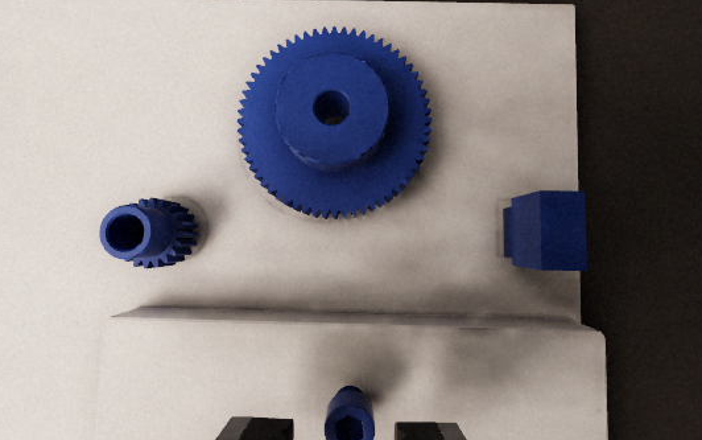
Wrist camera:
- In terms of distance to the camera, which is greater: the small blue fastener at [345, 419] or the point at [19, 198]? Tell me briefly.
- That's the point at [19, 198].
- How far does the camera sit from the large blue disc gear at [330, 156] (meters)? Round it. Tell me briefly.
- The large blue disc gear at [330, 156] sits about 0.09 m away.
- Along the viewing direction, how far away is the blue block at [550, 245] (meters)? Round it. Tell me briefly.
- Depth: 0.09 m.
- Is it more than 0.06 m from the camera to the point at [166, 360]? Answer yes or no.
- Yes
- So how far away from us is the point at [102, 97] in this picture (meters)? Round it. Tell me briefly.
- 0.12 m from the camera.
